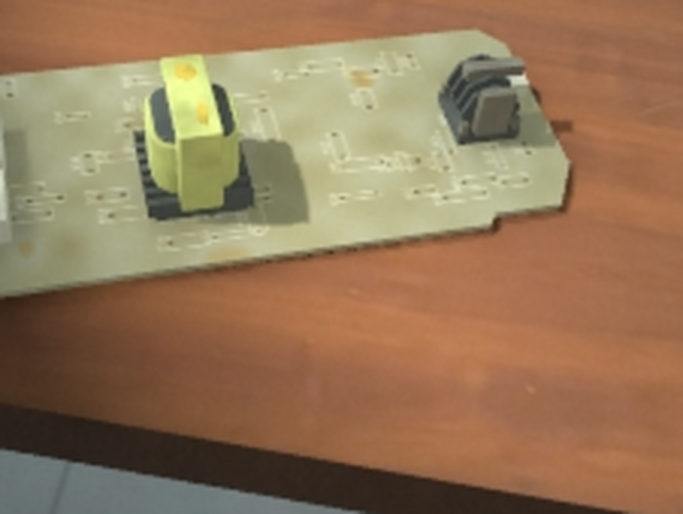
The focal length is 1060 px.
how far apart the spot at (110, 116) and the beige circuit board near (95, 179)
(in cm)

2 cm.

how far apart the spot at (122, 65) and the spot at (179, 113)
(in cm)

5 cm.

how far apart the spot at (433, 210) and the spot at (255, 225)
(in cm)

4 cm.

